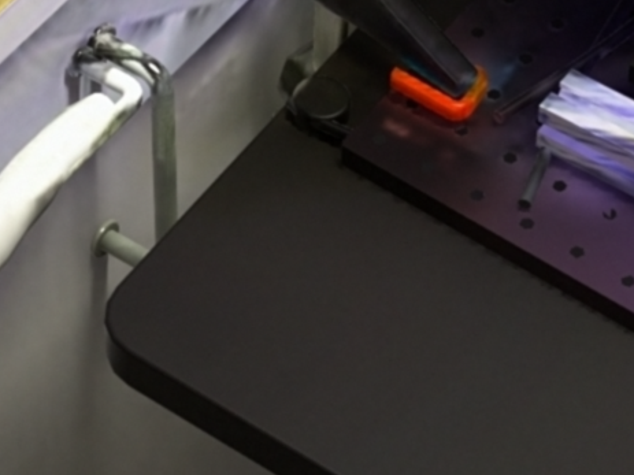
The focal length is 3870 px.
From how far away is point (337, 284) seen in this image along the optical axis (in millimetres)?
1605

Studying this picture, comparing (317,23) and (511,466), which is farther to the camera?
(317,23)

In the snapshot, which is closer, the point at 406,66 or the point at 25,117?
the point at 25,117

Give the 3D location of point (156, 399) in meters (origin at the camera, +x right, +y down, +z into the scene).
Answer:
(-0.066, 0.066, 1.591)

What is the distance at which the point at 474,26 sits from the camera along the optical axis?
5.518 feet

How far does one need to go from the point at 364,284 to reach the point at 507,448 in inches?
4.00

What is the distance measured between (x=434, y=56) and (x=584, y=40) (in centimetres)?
7.8

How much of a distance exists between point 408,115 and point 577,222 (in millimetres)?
91

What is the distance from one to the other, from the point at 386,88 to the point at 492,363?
15.6 centimetres

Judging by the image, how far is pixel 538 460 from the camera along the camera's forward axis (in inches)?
60.91

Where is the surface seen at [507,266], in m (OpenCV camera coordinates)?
(0.079, 0.012, 1.612)

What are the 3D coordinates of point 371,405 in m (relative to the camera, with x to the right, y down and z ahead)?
(0.022, 0.068, 1.564)

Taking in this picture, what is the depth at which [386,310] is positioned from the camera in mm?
1596

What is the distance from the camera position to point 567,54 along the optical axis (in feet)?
5.49

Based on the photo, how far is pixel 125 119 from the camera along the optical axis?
5.137 feet

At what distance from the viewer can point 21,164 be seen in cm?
152.9

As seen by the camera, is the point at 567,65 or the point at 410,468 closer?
the point at 410,468

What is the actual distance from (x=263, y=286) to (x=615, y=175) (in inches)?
6.06

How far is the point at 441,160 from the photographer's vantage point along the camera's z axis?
1632 millimetres

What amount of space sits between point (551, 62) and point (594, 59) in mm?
20

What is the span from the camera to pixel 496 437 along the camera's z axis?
61.19 inches
